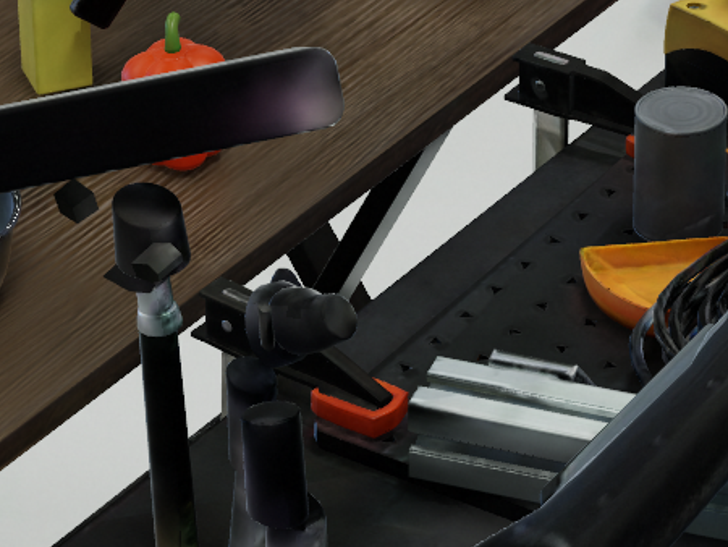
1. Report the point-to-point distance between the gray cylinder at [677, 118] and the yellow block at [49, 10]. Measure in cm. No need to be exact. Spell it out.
Thirty-four centimetres.
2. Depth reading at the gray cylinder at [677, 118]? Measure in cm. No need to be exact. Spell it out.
Two hundred eight centimetres.
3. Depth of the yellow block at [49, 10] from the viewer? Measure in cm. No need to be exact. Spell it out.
Two hundred twenty-three centimetres.
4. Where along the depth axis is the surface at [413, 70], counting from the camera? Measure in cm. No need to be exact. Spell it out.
Two hundred twenty-eight centimetres.
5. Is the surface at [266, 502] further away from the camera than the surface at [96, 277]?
No.
